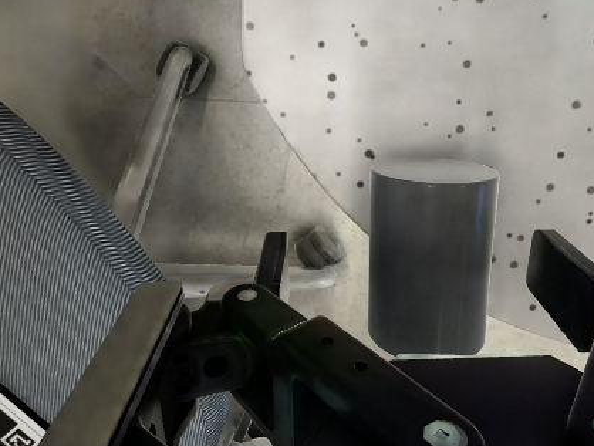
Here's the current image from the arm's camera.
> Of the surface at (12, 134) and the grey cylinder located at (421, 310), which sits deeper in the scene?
surface at (12, 134)
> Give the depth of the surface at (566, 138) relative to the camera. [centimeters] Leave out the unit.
17.6
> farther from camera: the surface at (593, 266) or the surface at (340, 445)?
surface at (593, 266)
